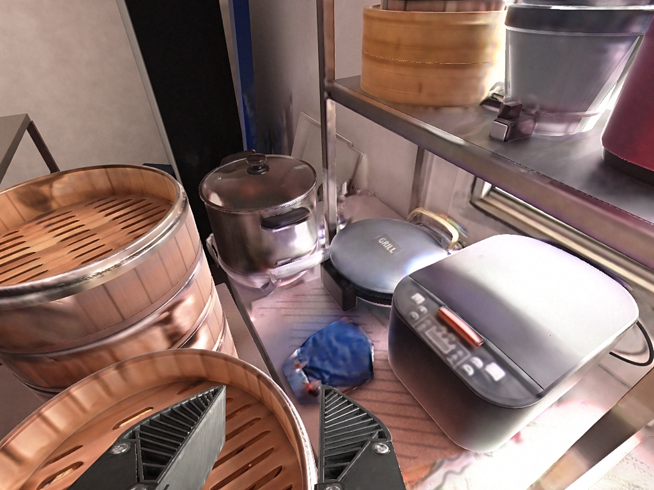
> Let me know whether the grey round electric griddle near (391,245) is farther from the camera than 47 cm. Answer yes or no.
Yes
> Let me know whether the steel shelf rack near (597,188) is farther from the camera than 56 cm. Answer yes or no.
No
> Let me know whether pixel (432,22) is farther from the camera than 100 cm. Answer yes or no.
No
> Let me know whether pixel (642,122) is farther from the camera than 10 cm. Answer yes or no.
Yes
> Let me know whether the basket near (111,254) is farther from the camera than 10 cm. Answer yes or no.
Yes
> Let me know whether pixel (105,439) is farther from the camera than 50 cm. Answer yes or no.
No
